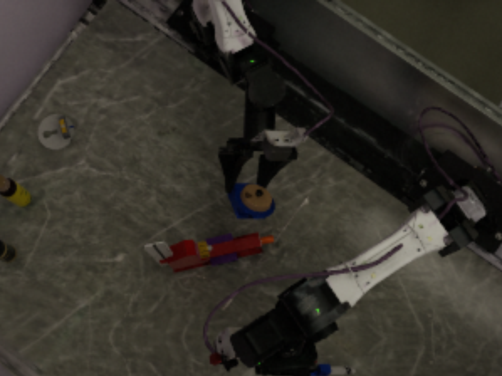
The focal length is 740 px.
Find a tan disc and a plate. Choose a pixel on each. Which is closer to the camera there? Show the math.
Tan disc: at (259, 202), depth ~ 133.7 cm
Plate: at (51, 143), depth ~ 154.3 cm
Depths: 133.7 < 154.3
Answer: tan disc
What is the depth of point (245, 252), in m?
1.483
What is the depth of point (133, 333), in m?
1.478
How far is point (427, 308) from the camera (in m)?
1.451
